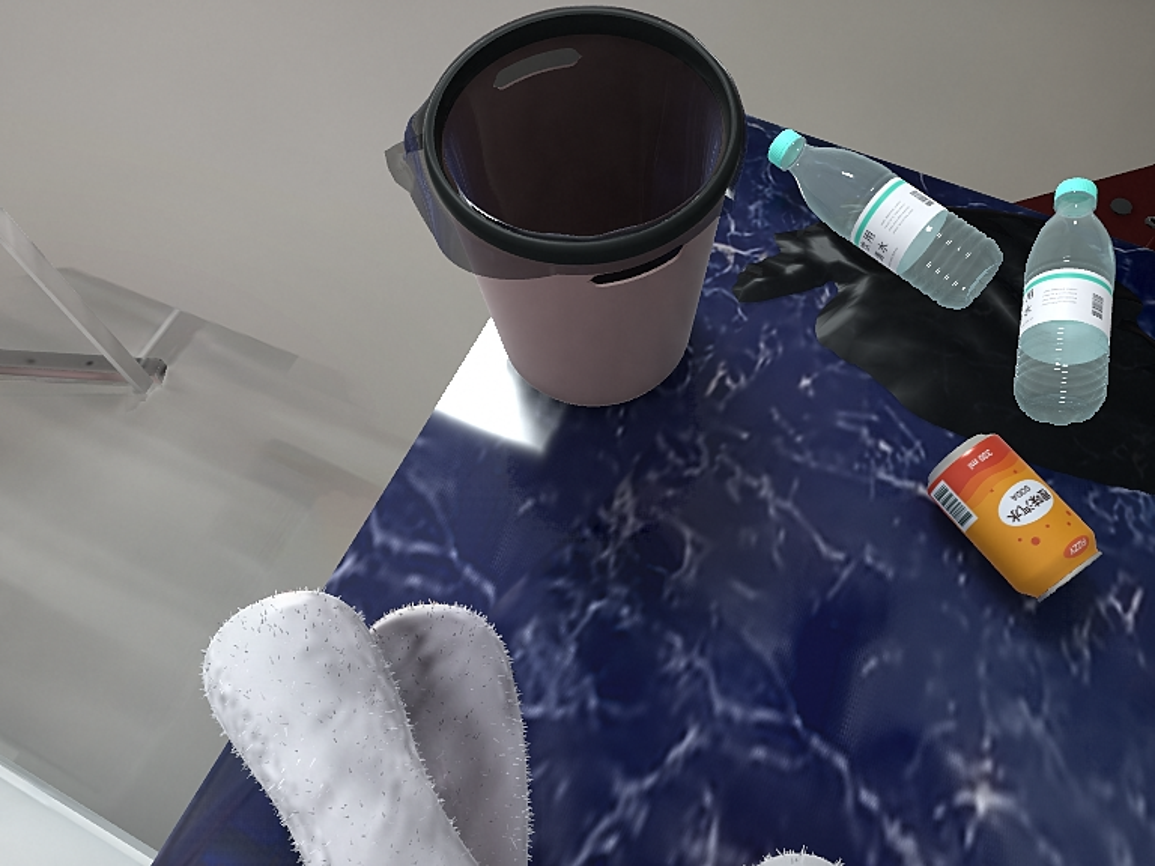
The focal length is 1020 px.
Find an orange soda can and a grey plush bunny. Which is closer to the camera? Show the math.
Orange soda can: at (1023, 534), depth: about 70.4 cm
Grey plush bunny: at (333, 713), depth: about 56.6 cm
Compare the depths: 56.6 < 70.4
Closer to the camera: grey plush bunny
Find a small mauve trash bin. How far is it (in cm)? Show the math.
Location: (543, 160)
Opposite edges: (498, 27), (691, 330)
Size in pixels = sqrt((691 - 498)^2 + (330 - 27)^2) = 359 px
True size: about 25.2 cm
Depth = focal length * true size / size in pixels = 1020 * 25.2 / 359 = 71.6 cm
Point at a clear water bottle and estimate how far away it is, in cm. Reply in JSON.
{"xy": [1074, 393], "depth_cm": 74.0}
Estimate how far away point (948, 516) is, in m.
0.757
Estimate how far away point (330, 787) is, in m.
0.547
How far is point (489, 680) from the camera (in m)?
0.648
